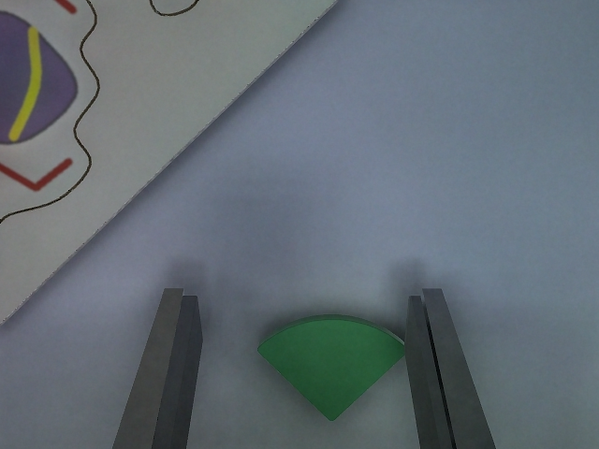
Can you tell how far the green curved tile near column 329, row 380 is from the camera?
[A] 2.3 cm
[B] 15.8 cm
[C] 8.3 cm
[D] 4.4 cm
B
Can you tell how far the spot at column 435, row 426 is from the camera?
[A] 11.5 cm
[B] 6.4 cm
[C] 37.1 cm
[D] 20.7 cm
A
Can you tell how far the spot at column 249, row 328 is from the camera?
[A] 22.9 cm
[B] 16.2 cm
B
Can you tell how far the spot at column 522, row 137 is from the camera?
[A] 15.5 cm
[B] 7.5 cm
A
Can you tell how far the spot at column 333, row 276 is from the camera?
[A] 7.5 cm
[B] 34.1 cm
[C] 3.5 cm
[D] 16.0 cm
D
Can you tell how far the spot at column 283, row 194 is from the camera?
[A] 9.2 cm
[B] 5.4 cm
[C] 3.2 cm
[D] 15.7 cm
D
